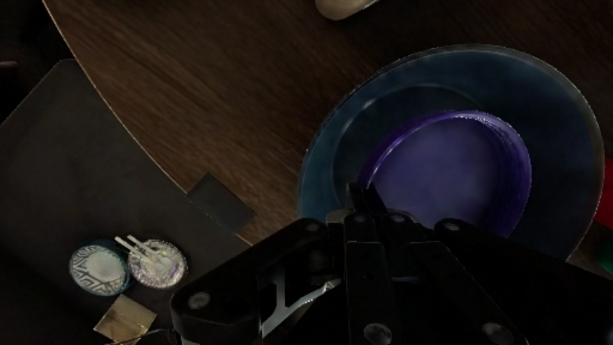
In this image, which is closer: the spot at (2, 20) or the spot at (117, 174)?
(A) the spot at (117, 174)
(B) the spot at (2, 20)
(A)
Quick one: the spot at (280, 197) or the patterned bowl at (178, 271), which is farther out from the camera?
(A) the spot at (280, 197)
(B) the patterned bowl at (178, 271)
(B)
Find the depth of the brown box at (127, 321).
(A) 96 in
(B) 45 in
(B)
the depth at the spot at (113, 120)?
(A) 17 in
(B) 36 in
(B)
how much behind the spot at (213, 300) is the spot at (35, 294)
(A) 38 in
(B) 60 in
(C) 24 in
(A)
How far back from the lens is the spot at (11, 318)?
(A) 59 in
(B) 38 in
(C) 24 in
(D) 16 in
(B)
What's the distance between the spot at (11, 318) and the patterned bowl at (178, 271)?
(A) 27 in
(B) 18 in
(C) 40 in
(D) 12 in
(B)
